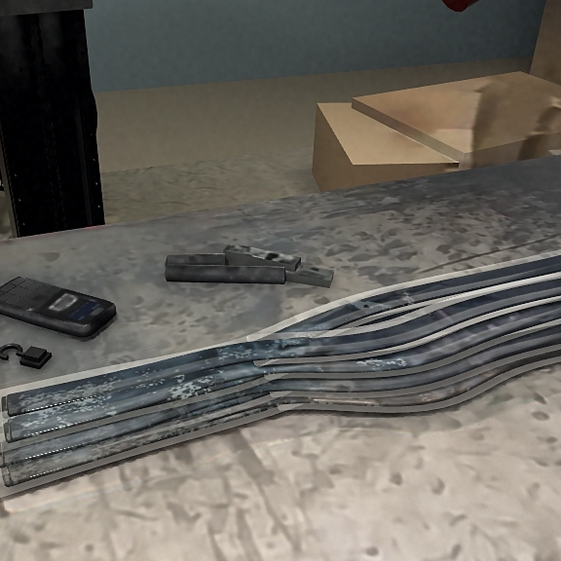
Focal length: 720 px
> Need to know the nearer one: the point at (493, 501) or the small black mobile phone at (73, 316).
point at (493, 501)
> What is the distance between the camera and the point at (164, 500) (centimeters)? Leave out the unit.
47.3
> is the point at (383, 361) further away than 38 centimeters from cam
Reply YES or NO.
YES.
> i need the depth for the point at (508, 297)
In centimeters, please. Leave out the unit.
66.0
> Work out which of the point at (224, 218) and the point at (272, 515) is closer to the camera.
point at (272, 515)
> Is the gap between the camera and the point at (318, 467) smaller than 100 centimeters? Reply YES or NO.
YES.
